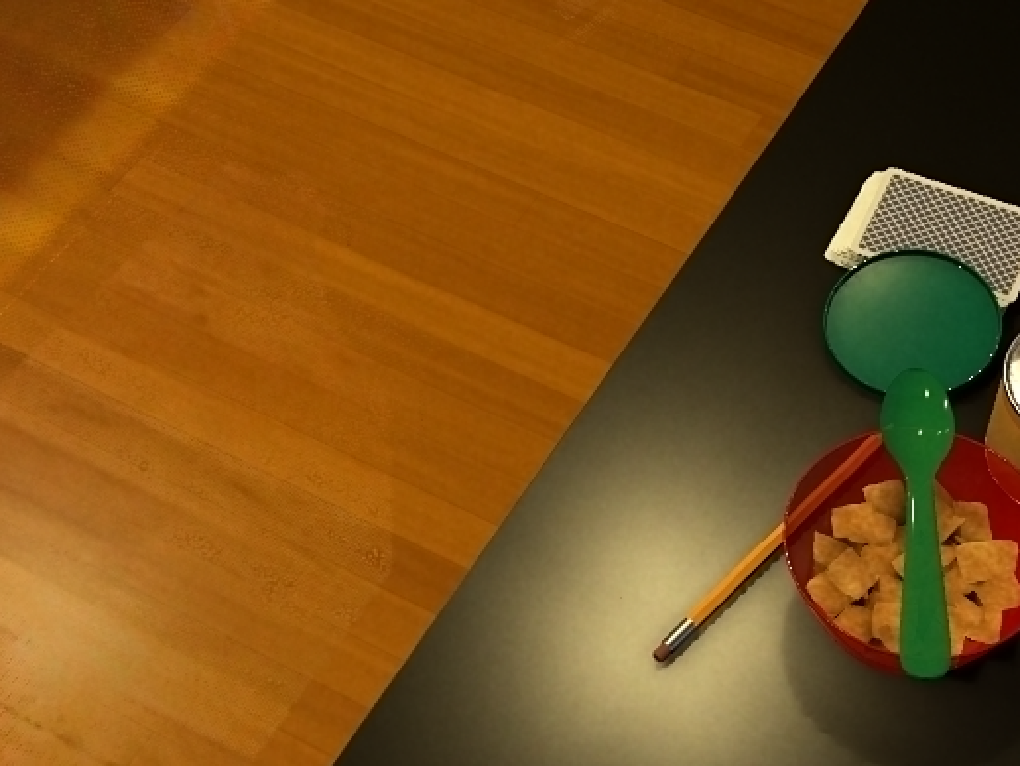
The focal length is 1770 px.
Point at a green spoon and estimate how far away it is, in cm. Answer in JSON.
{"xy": [926, 436], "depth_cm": 81.6}
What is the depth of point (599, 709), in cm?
79.8
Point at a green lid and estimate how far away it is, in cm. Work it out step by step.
Pixel: (889, 306)
Edge pixels: (823, 321), (1002, 321)
Size in pixels = 1002 - 823 = 179 px
True size ≈ 9.1 cm
Depth = focal length × true size / size in pixels = 1770 × 9.1 / 179 = 90.0 cm
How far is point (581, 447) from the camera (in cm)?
87.5
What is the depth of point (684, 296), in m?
0.93
